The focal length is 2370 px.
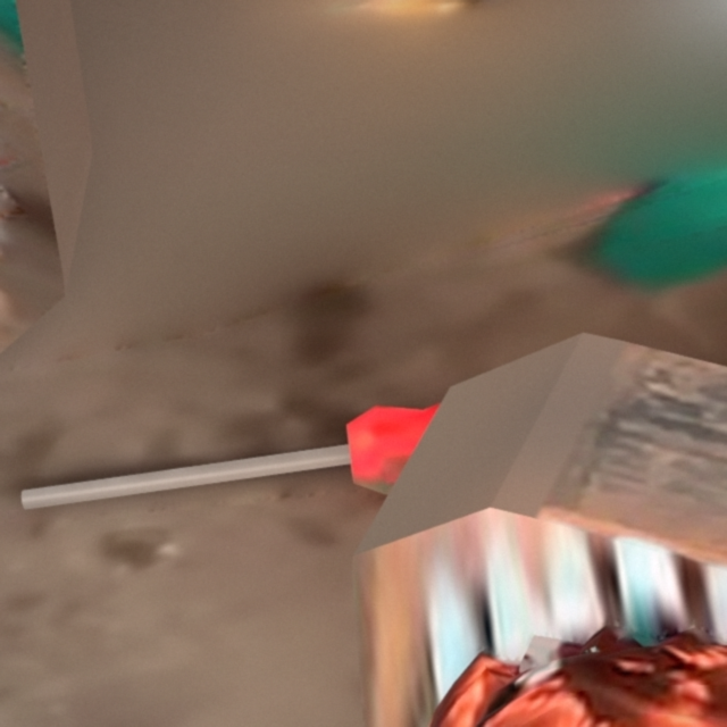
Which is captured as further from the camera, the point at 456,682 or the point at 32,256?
the point at 32,256

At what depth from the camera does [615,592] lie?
1.102 feet

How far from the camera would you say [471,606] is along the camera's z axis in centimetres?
35.1

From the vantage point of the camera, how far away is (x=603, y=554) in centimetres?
33.2

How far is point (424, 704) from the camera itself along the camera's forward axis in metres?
0.372

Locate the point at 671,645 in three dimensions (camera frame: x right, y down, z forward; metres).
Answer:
(0.043, 0.040, 0.333)

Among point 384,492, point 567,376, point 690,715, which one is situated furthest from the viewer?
point 384,492

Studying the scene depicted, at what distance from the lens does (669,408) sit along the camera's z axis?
34.8 centimetres

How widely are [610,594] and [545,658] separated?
1.6 cm

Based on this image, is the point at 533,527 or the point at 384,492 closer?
the point at 533,527

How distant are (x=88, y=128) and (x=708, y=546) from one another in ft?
0.831

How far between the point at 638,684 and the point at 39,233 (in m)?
0.214

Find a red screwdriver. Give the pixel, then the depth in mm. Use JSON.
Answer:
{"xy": [378, 456], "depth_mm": 483}

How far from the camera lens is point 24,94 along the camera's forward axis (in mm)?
475

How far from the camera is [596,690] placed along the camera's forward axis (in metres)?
0.333

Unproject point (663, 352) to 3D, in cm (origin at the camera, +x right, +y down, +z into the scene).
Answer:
(4.5, -0.2, 35.6)

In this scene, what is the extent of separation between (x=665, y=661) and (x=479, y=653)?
0.035 meters

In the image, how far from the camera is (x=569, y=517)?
33.2 centimetres
